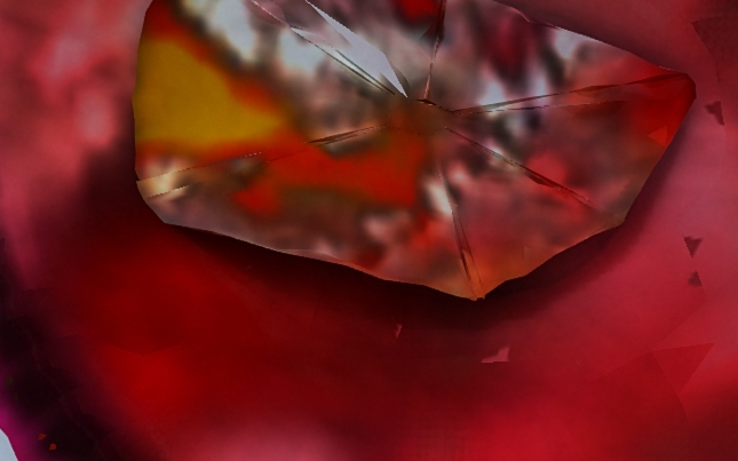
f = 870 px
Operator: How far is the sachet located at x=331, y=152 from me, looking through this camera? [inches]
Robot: about 5.5 inches
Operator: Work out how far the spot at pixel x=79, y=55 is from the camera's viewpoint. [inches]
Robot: about 5.2 inches
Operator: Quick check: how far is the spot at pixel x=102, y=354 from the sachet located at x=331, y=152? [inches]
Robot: about 1.9 inches
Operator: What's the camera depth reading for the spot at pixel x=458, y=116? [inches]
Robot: about 5.6 inches
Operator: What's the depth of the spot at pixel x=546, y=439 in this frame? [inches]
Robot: about 5.0 inches
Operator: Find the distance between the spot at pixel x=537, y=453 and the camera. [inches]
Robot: about 4.9 inches
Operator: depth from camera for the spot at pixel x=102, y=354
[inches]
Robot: about 4.7 inches
